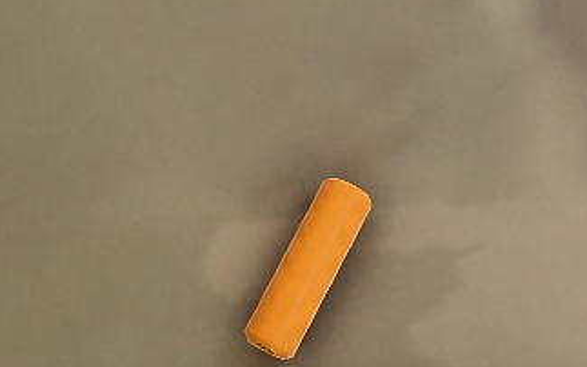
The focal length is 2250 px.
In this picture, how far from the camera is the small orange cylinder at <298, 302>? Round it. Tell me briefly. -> The small orange cylinder at <298, 302> appears at a camera distance of 21 inches.
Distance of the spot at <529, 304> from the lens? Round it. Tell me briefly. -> The distance from the camera to the spot at <529, 304> is 21 inches.
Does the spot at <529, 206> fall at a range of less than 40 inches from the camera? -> yep
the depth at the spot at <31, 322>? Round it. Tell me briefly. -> The depth of the spot at <31, 322> is 21 inches.
